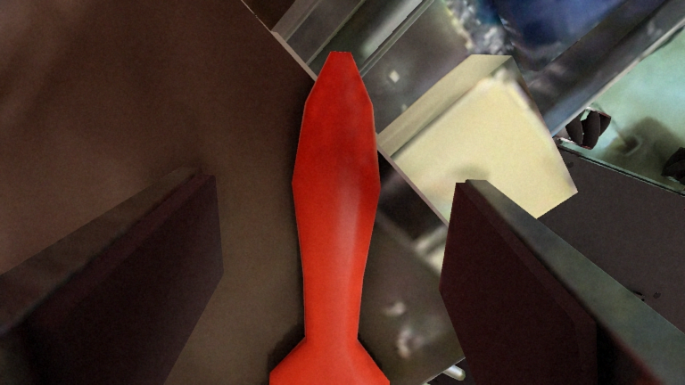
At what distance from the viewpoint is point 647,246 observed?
0.638 m

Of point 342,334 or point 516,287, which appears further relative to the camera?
point 342,334

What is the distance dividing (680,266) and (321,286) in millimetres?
834

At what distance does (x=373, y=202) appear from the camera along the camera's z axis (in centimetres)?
8.0

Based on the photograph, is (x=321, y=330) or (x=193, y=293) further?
(x=321, y=330)

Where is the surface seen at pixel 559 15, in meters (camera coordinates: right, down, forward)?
(0.147, -0.120, 0.246)

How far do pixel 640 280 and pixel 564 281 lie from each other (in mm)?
826

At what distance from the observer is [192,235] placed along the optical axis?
6.0 centimetres

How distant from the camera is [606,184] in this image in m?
0.602

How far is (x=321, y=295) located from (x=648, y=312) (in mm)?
65

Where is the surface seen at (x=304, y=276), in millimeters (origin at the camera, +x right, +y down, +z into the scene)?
(-9, 21, 89)

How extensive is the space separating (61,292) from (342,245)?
0.054m

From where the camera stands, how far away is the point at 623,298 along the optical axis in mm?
37

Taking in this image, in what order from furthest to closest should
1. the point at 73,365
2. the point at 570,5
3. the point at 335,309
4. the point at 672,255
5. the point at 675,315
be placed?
the point at 675,315
the point at 672,255
the point at 570,5
the point at 335,309
the point at 73,365

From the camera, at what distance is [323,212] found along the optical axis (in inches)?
3.12

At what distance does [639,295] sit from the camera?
66.1cm

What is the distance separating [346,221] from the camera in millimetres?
80

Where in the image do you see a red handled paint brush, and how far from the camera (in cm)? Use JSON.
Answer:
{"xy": [336, 181], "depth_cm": 7.6}
